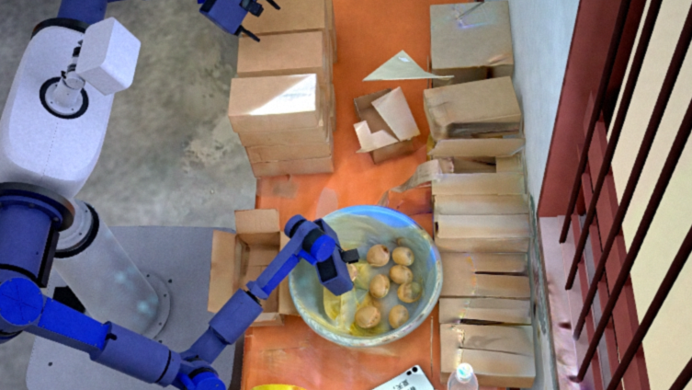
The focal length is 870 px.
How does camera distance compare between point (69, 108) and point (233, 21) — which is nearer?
point (69, 108)

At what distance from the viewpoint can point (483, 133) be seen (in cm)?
206.0

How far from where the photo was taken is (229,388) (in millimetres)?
2372

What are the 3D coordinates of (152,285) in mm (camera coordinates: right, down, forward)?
(-563, 263, 2528)

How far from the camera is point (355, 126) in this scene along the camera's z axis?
2.214m

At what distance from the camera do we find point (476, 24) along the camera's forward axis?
2.222 metres

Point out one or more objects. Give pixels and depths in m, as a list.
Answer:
- brown cardboard box (469, 57): 2.171 m
- packed carton (245, 107): 2.004 m
- open small box (387, 108): 2.228 m

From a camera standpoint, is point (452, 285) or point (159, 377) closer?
point (159, 377)

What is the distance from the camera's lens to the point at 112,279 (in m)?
2.198

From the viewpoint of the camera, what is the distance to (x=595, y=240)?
154.1cm

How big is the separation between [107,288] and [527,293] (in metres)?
1.041

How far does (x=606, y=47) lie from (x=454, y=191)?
2.187 ft

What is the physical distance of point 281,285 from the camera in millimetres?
2006

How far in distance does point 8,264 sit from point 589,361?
103.9 cm

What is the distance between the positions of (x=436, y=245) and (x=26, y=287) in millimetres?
914

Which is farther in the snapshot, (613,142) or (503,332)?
(503,332)

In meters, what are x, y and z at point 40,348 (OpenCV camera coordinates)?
(-0.867, 0.435, 2.468)

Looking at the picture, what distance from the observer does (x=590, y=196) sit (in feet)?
5.204
